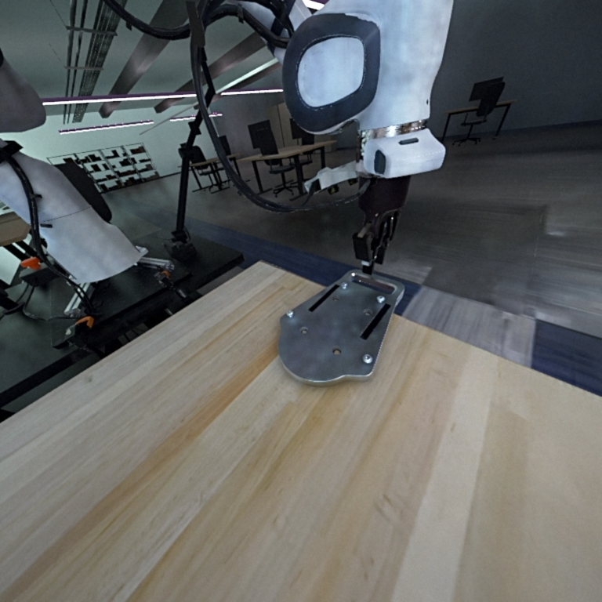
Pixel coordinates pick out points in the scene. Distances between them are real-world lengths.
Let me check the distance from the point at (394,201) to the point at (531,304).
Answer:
roughly 1589 mm
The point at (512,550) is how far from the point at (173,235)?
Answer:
They're about 848 mm apart.
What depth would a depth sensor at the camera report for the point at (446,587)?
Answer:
Looks like 150 mm.
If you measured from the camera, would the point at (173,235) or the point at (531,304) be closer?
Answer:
The point at (173,235).
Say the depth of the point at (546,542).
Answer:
Close to 158 mm.
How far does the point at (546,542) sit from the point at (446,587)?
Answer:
It comes to 94 mm.
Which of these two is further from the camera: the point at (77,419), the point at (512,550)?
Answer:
The more distant is the point at (77,419).
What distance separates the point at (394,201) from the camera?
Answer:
That's 283 mm.
